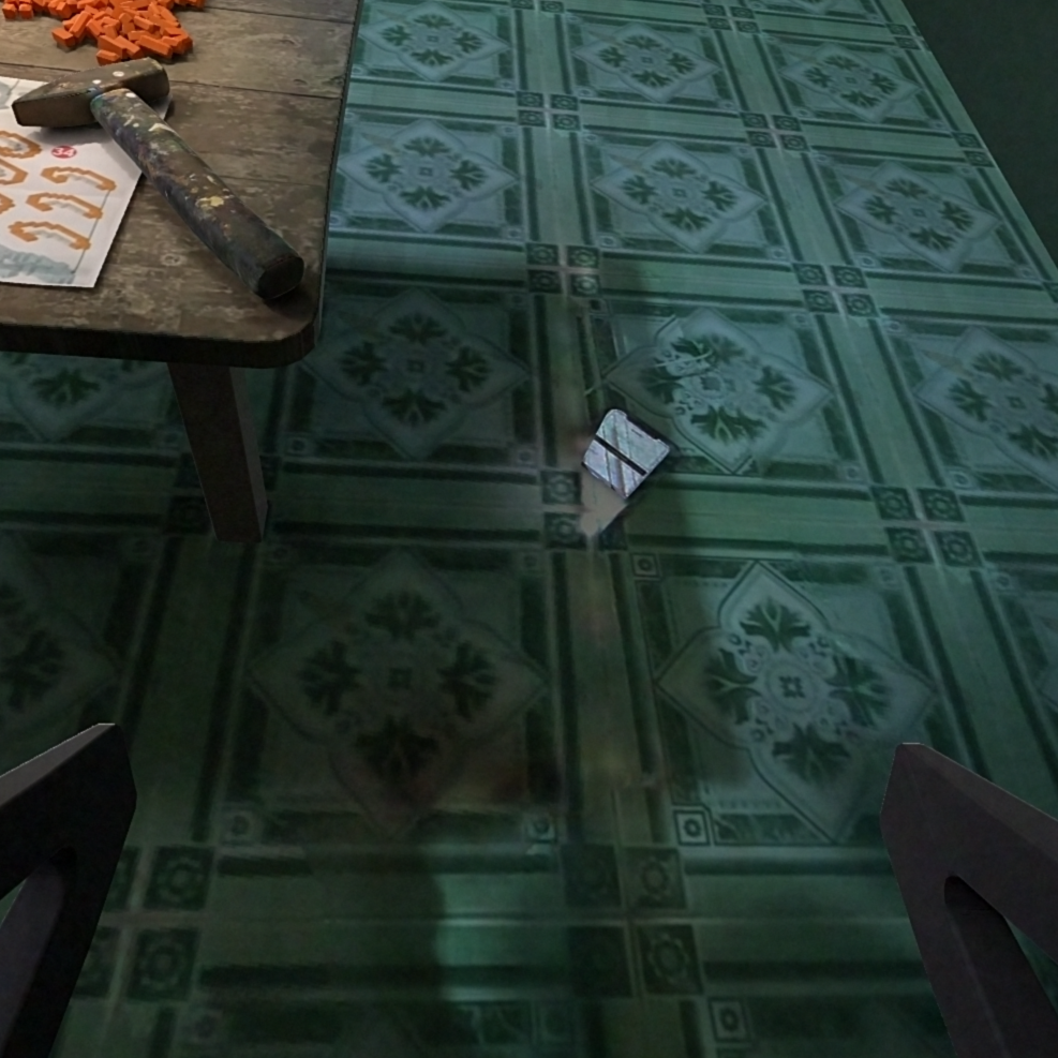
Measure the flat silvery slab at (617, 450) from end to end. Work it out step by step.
Actual span ≈ 6.6 cm
Opposite edges: (596, 434), (648, 473)
Apparent span = √((648 - 596)² + (473 - 434)²) = 65 px
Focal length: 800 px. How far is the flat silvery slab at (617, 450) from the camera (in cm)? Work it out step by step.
Distance = focal length · actual span / apparent span = 800 · 6.6 / 65 = 81.2 cm
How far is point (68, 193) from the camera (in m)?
0.464
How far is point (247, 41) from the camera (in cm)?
58.2
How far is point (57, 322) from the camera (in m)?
0.409
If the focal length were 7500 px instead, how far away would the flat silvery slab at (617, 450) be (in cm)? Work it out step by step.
Distance = focal length · actual span / apparent span = 7500 · 6.6 / 65 = 761.5 cm
